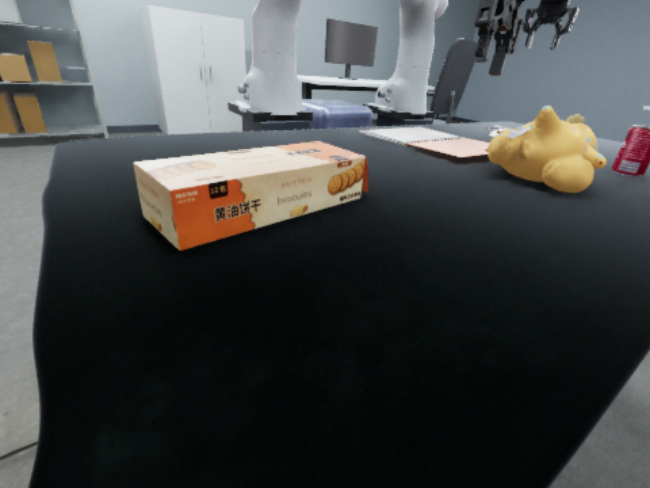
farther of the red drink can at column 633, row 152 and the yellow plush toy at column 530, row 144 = the red drink can
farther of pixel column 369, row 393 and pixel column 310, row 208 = pixel column 310, row 208
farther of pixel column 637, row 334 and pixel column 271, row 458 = pixel column 637, row 334
